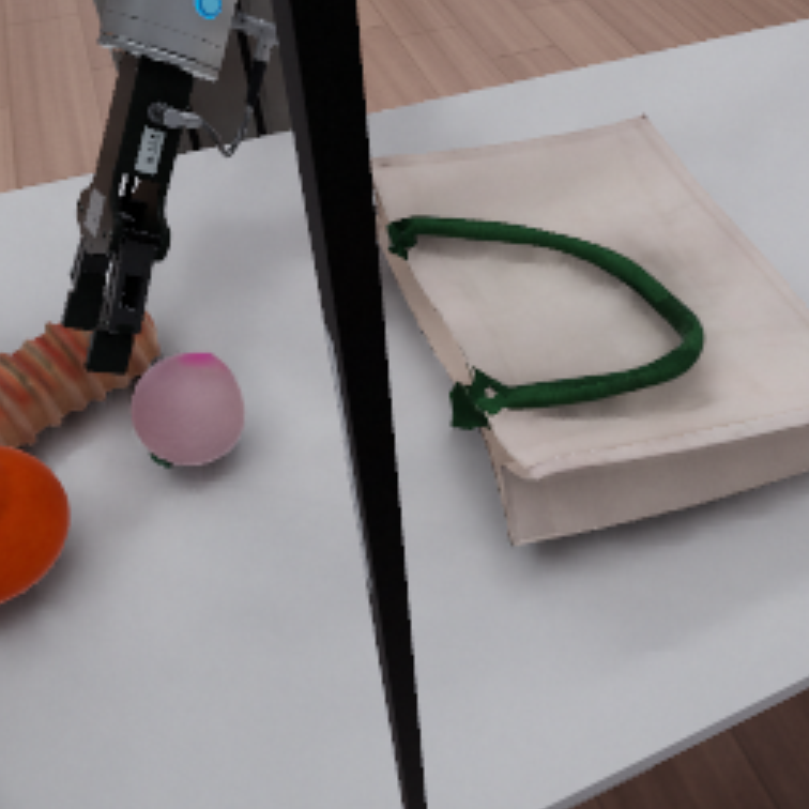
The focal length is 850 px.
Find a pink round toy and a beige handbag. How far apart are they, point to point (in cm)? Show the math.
Pink round toy: at (178, 431), depth ≈ 47.1 cm
Beige handbag: at (576, 345), depth ≈ 50.9 cm
Difference in the image plane ≈ 23.1 cm
Depth difference = 50.9 − 47.1 = 3.8 cm
Distance = √(difference in the image plane² + depth difference²) = √(23.1² + 3.8²) = 23.4 cm
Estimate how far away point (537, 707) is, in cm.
41.6
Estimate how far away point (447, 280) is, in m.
0.545
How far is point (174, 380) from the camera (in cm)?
47.7
